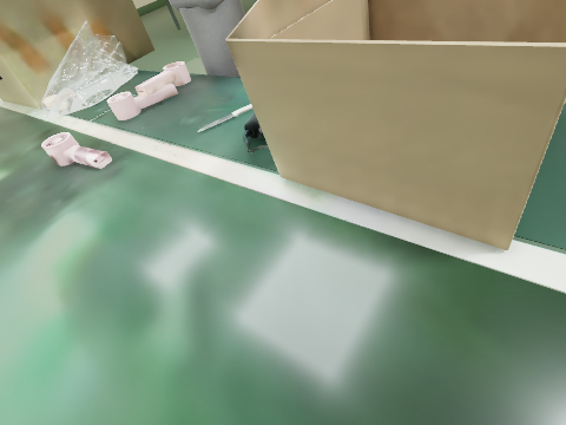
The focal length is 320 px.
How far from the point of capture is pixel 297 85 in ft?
1.111

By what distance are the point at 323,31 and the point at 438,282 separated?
0.386m

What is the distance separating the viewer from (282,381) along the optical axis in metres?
0.295

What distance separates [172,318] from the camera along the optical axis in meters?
0.379

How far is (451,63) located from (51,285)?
0.555 metres

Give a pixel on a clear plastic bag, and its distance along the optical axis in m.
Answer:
(84,67), 1.051 m

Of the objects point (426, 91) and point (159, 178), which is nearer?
point (426, 91)

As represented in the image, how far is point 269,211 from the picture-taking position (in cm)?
46.4

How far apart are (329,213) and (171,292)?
0.224 meters

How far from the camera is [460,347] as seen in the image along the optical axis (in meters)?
0.272

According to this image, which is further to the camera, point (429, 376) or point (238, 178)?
point (238, 178)

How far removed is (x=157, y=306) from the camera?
1.302 feet

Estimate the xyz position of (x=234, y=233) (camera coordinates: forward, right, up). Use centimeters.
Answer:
(45.2, -6.7, -2.9)

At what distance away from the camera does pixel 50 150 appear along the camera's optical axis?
720mm

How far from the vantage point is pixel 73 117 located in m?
0.963

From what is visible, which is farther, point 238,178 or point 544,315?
point 238,178

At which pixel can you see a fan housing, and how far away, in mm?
[178,72], 906 mm

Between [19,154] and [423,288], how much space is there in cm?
100.5

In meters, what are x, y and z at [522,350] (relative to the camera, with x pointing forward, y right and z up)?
(0.257, 0.205, -0.117)
